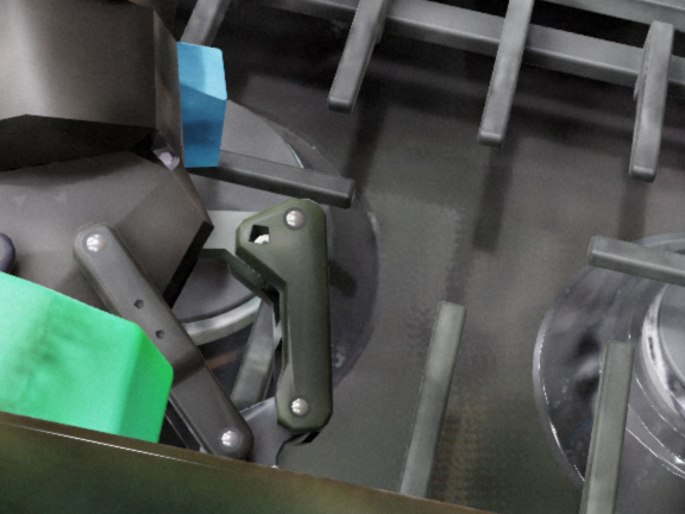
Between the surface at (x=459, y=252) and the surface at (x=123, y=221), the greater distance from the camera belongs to the surface at (x=459, y=252).
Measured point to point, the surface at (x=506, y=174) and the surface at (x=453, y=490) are 15.1 centimeters apart.
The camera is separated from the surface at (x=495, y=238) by 62.9 centimeters.
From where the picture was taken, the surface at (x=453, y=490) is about 55.8 centimeters away.
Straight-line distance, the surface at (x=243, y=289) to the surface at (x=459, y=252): 10.5 centimeters.
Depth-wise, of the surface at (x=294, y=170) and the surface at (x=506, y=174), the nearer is the surface at (x=294, y=170).
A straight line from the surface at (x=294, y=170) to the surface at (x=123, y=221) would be 15.8 centimeters long.
